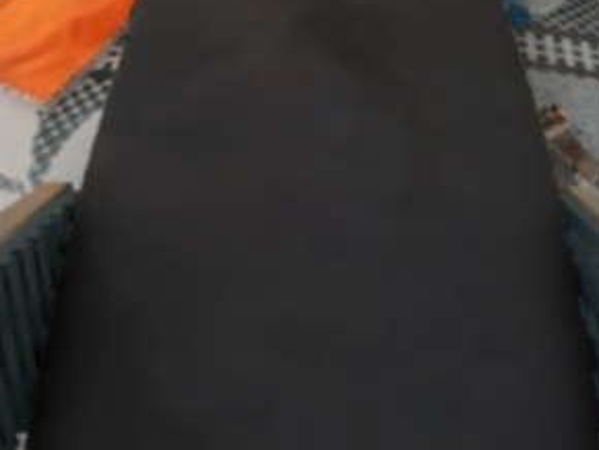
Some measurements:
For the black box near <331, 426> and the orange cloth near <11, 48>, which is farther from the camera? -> the orange cloth
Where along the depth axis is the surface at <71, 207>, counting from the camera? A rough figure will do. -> 9cm
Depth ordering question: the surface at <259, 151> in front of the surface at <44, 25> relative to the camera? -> yes
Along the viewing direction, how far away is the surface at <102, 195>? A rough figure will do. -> 9cm
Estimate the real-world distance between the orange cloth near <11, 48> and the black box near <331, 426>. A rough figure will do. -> 15cm
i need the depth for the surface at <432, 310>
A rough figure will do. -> 8cm
